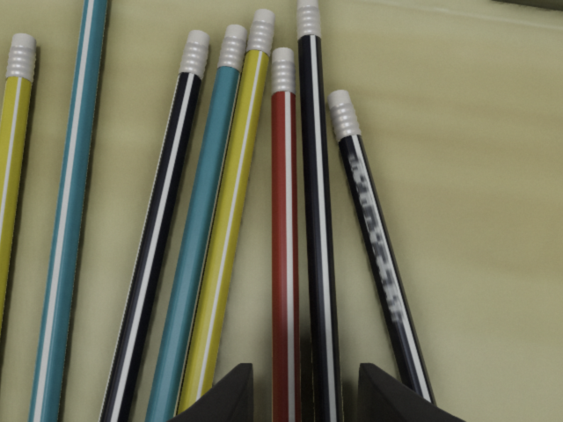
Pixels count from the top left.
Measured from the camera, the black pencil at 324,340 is 14 cm away.
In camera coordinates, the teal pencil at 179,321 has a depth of 14 cm.
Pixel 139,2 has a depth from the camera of 18 cm.
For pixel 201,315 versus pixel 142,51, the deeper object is pixel 142,51.
